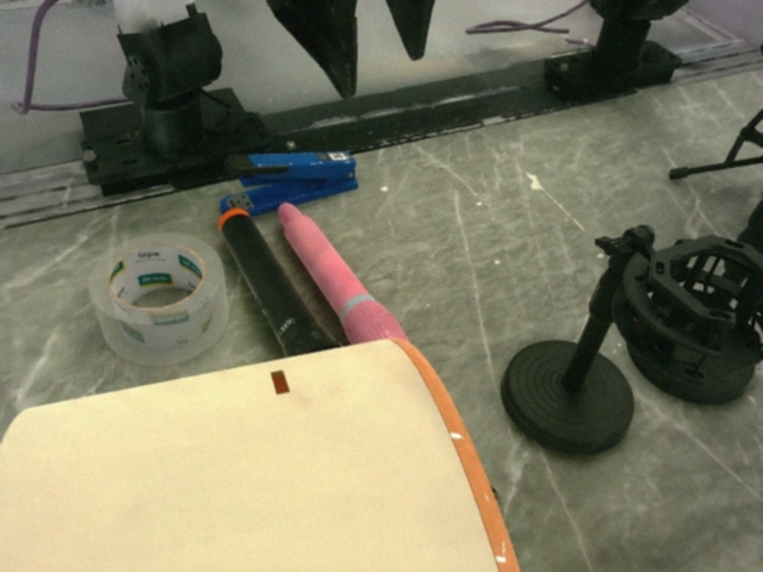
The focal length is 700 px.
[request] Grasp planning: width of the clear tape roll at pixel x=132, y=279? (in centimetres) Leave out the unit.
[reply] 10.5
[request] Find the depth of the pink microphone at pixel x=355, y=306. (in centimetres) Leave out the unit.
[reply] 59.9
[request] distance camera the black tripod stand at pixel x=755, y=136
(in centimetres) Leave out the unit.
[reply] 79.4
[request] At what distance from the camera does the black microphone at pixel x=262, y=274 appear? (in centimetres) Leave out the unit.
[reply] 62.3
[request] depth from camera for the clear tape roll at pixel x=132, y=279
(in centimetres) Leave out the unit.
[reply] 62.6
